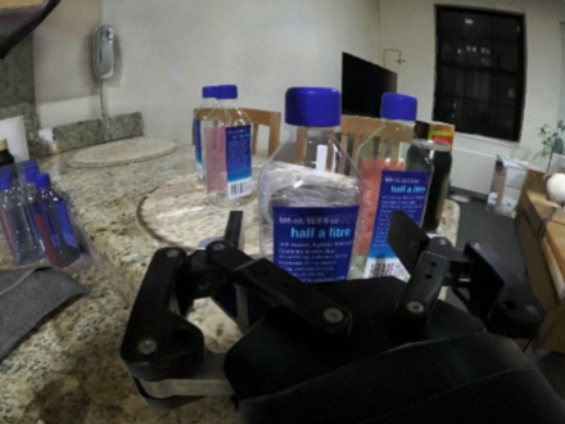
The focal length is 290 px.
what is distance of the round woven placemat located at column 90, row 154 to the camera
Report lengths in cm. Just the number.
75.4
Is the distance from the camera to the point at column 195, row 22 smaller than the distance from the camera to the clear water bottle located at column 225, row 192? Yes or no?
no
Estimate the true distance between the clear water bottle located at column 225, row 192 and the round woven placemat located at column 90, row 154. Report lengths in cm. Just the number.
65.5
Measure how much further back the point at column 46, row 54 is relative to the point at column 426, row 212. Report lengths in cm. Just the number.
31.4
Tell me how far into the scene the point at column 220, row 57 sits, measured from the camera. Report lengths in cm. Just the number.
133.7
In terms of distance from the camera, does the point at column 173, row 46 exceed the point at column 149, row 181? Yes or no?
yes
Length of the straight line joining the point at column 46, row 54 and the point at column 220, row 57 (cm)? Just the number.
89.5
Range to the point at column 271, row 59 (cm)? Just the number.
166.7
